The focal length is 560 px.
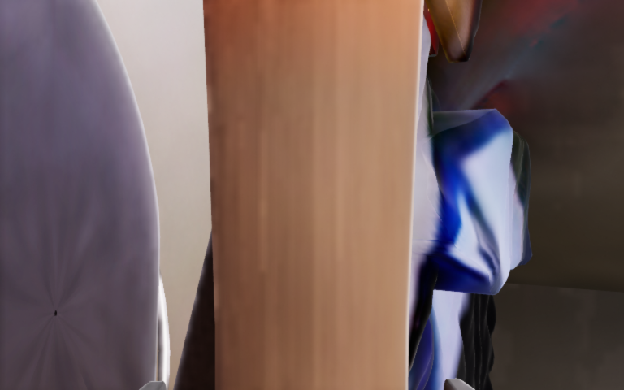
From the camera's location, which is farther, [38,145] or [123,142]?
[123,142]

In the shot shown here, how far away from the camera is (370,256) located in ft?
0.262

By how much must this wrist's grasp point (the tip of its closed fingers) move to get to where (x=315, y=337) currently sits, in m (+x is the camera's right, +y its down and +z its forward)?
(0.002, -0.021, -0.031)

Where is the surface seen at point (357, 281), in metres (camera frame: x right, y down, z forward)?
(0.006, 0.012, 0.079)

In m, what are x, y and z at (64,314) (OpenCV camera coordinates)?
(-0.056, 0.027, 0.127)

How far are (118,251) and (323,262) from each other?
0.081 m

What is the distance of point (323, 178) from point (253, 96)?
0.59 inches

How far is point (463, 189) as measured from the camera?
62.4cm

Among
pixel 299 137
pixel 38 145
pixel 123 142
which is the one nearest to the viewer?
pixel 299 137

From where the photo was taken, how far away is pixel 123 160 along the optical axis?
142 mm

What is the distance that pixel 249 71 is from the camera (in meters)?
0.078

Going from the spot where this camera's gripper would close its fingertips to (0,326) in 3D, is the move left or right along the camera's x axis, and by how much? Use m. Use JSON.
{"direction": "left", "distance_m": 0.061}

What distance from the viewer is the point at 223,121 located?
8.2 cm

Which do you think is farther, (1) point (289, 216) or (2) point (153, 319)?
(2) point (153, 319)

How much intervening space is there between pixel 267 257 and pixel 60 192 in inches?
2.70

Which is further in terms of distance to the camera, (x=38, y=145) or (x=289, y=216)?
(x=38, y=145)

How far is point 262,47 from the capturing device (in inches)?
3.03

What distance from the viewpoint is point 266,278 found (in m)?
0.079

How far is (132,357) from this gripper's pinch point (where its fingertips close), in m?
0.058

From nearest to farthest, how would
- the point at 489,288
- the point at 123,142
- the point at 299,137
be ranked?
the point at 299,137, the point at 123,142, the point at 489,288

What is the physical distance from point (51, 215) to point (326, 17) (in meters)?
0.081

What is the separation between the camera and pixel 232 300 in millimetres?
83

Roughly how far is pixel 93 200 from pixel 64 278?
0.019 m

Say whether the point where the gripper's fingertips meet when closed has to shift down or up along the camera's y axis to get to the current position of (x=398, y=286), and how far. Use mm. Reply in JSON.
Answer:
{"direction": "up", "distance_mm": 27}

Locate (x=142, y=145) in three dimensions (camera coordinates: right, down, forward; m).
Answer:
(-0.046, -0.013, 0.153)

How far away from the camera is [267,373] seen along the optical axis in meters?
0.080
